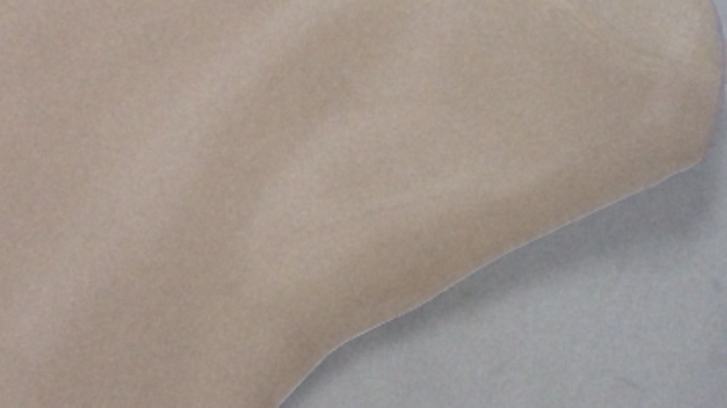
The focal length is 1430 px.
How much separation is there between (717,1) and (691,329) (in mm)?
110

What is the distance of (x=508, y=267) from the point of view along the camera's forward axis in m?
0.367

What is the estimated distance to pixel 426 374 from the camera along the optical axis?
350 millimetres

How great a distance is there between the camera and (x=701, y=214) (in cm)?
37.6

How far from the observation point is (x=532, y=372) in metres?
0.350

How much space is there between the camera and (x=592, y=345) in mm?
354

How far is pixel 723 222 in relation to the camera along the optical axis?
1.229 feet

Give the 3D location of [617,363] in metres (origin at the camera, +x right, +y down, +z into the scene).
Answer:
(0.061, 0.038, 0.352)

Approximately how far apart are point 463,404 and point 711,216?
0.085 metres

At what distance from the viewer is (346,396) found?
1.136 ft

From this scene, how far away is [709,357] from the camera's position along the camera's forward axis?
353 millimetres

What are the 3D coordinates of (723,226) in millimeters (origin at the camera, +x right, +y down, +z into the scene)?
(92, 6, 374)

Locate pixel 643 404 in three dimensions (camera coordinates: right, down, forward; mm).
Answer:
(66, 47, 346)

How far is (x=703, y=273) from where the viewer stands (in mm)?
366
